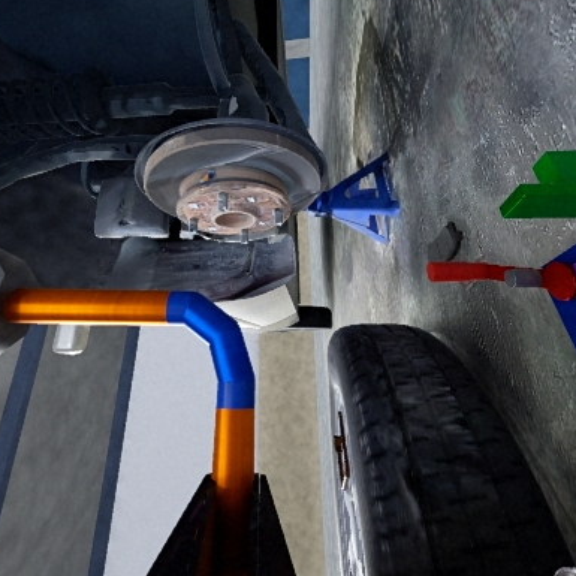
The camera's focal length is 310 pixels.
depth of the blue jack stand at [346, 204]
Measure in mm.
Roughly 797 mm
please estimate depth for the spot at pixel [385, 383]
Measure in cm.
Roughly 43.1 cm
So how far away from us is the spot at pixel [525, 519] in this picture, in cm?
Roughly 34.7 cm
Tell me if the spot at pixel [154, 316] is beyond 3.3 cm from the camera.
Yes
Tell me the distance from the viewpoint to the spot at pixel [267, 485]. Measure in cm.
Roughly 6.6 cm
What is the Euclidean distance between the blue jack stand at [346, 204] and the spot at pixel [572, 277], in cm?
Roughly 59.0 cm
